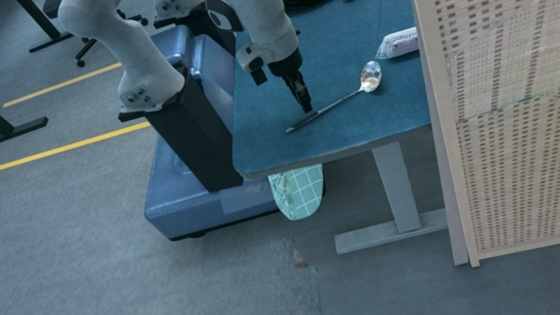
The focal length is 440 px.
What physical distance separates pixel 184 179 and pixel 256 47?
3.265 feet

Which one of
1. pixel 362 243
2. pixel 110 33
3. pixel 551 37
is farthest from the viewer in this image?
pixel 362 243

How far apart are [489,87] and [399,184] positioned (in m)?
0.576

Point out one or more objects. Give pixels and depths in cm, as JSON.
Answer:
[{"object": "silver ladle", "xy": [371, 78], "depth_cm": 107.8}]

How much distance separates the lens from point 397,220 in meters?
1.539

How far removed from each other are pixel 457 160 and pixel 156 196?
3.889 ft

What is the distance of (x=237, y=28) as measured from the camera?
0.873 metres

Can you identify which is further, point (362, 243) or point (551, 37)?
point (362, 243)

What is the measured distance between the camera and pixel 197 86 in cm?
144.8

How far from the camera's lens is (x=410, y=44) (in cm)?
106.7

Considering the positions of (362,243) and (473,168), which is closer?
(473,168)

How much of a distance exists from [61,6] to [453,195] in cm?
107.2

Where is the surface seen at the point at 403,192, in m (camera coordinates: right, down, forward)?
(0.396, 0.110, 1.417)

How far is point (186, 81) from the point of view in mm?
1391

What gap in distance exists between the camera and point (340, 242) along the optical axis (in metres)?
1.667

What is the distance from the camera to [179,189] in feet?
5.739

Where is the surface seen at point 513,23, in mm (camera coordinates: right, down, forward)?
(397, -227, 747)

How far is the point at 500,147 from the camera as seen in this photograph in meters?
1.007
